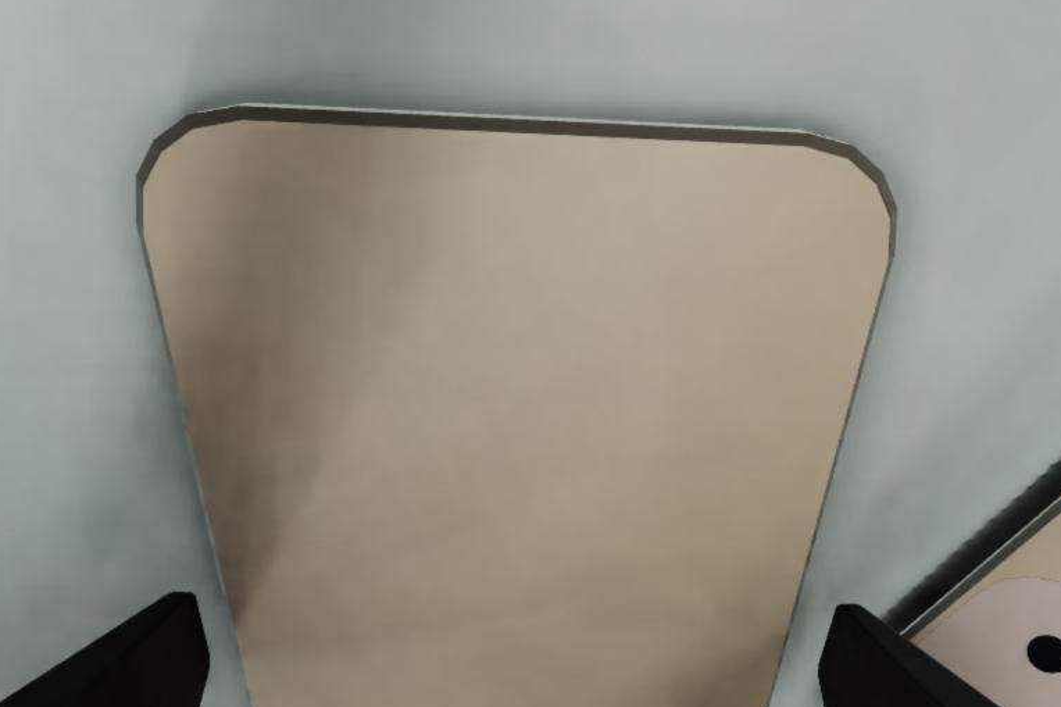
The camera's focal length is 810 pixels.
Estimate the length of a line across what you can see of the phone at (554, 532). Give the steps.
True size ≈ 7.8 cm
Edges: (204, 516), (813, 545)
Size in the image = √((813 - 204)² + (545 - 516)²) = 610 px
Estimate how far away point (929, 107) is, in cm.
8.5
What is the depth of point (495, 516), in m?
0.101
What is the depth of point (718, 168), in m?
0.080
